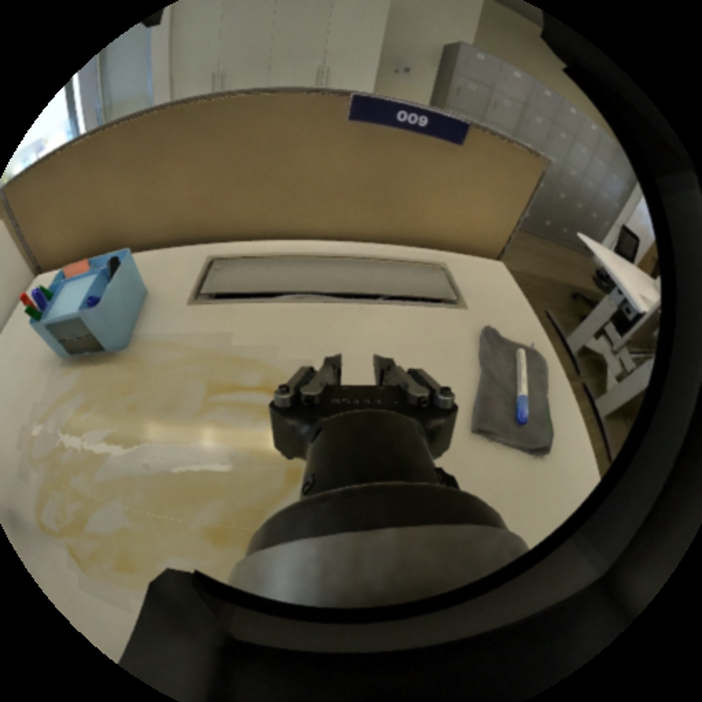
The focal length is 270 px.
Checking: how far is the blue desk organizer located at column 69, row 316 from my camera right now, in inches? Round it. Close to 9 in.
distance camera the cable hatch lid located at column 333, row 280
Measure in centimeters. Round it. Roughly 46 cm.
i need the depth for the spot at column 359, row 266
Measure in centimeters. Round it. Approximately 49 cm.
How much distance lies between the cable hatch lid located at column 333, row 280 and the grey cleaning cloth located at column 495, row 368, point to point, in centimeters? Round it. Roughly 31 cm.
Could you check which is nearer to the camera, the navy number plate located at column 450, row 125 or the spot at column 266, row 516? The spot at column 266, row 516 is the nearer one.
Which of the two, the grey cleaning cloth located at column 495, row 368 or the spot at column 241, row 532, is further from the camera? The grey cleaning cloth located at column 495, row 368, by depth.
